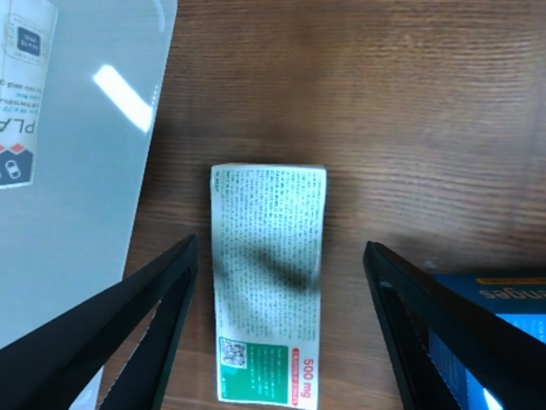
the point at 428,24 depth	9.1 cm.
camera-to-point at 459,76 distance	9.6 cm.
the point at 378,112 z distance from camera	10.4 cm.
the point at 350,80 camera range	10.1 cm.
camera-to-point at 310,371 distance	11.7 cm.
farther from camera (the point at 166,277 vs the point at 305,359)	The point at 305,359.
